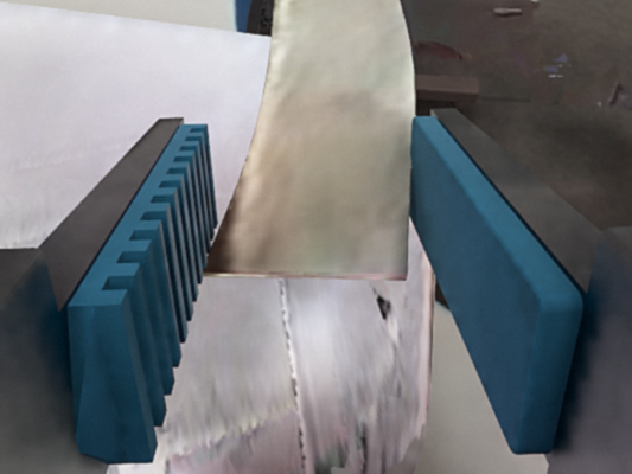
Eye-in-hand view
<question>Work out how far pixel (414, 320) is from the camera's viewpoint.</question>
<answer>approx. 141mm</answer>
<question>Find the depth of the curved beige strip @ (353, 129).</question>
<answer>approx. 88mm</answer>
<question>What's the spatial distance between pixel (127, 146) and the curved beige strip @ (353, 129)?</question>
<answer>approx. 88mm</answer>
<question>In the actual world, pixel (423, 167) is how far from pixel (414, 320)?</question>
<answer>approx. 71mm</answer>
<question>Determine whether pixel (122, 147) is located at a distance greater than 300mm from the camera.</question>
<answer>no</answer>
